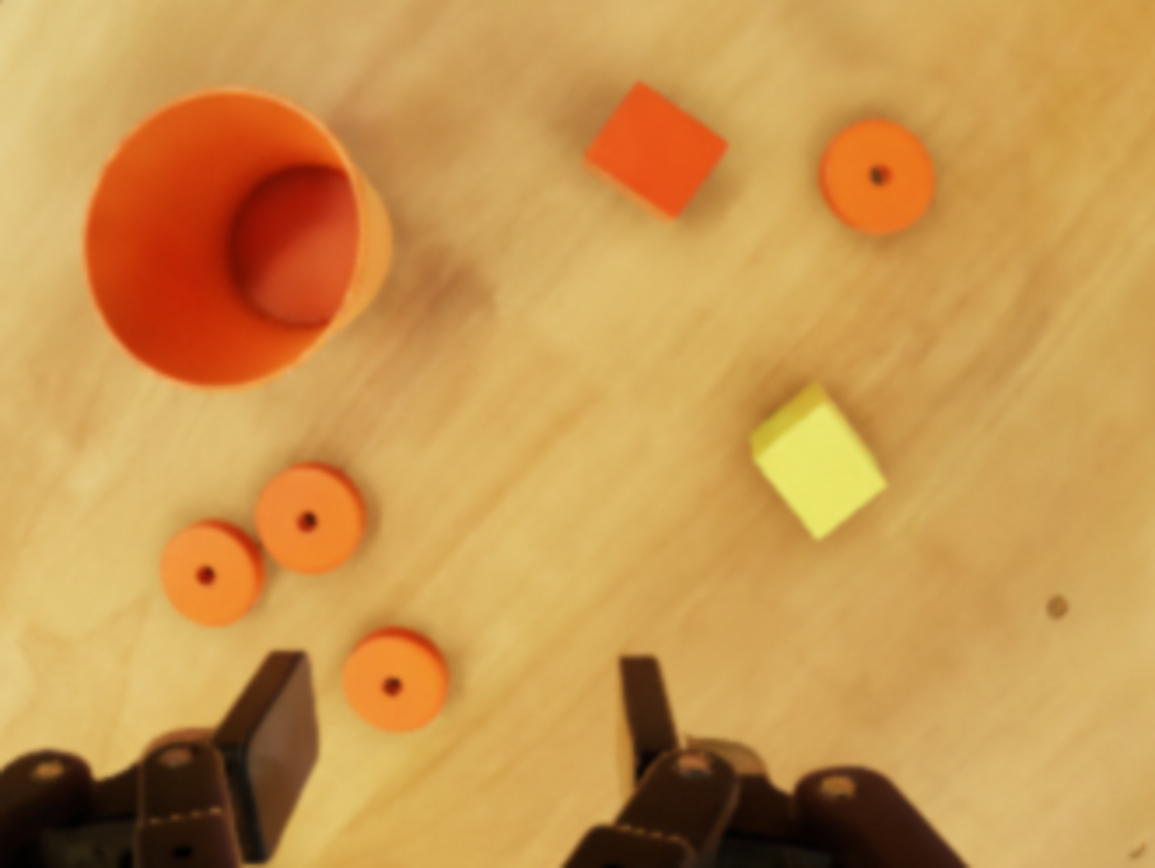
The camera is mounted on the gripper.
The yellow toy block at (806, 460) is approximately 1.1 in in width.
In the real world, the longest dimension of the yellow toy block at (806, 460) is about 1.6 in.
